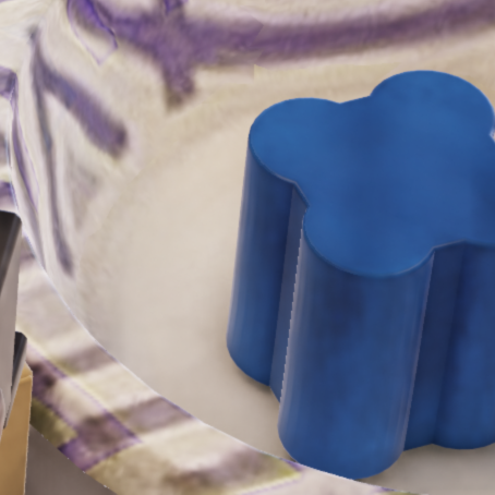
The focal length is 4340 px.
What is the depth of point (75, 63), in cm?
62.4
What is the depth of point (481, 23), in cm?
65.3
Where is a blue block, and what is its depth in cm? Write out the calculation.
Pixel: (403, 205)
Opposite edges: (378, 85), (378, 474)
Apparent size = 474 - 85 = 389 px
Physical size ≈ 5.4 cm
Distance from the camera = focal length × physical size / apparent size = 4340 × 5.4 / 389 = 60.2 cm
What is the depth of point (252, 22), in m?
0.648
